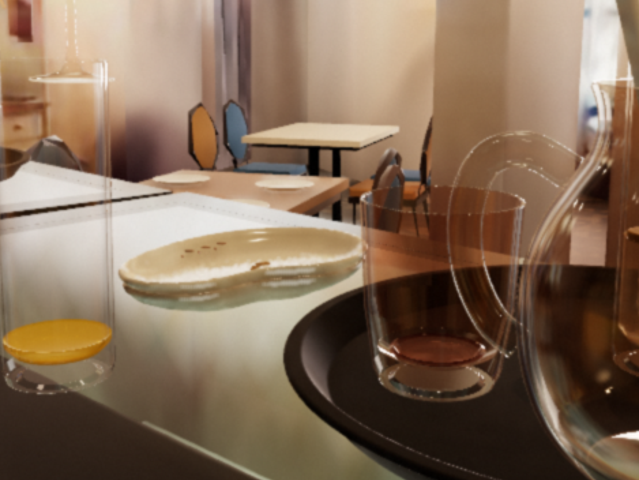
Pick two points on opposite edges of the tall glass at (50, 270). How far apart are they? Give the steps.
Actual span ≈ 16.7 cm
Endpoints: (45, 57), (53, 393)
Span in the image = sqrt((53 - 45)^2 + (393 - 57)^2) = 336 px
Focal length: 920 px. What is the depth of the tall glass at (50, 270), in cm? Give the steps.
Depth = focal length * actual span / span in the image = 920 * 16.7 / 336 = 45.7 cm
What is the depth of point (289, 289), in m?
0.615
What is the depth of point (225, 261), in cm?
67.6
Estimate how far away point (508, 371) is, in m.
0.492
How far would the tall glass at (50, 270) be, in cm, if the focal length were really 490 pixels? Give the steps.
Depth = focal length * actual span / span in the image = 490 * 16.7 / 336 = 24.4 cm
